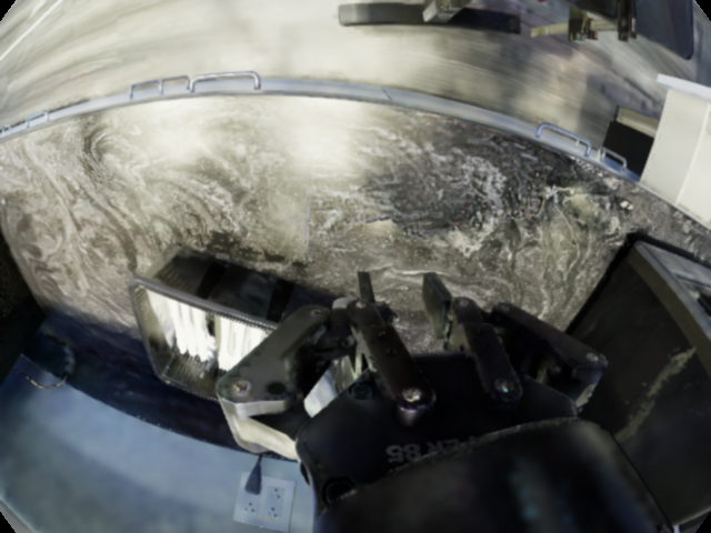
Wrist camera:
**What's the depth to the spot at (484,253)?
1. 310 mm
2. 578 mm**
1

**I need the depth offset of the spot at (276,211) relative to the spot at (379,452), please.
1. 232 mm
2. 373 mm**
1

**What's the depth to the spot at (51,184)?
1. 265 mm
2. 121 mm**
1

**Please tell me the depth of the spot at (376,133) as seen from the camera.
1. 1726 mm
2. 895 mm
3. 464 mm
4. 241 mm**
4

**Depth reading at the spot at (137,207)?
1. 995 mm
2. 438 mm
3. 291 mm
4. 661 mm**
3

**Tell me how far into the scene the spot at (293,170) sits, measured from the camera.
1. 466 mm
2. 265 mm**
2

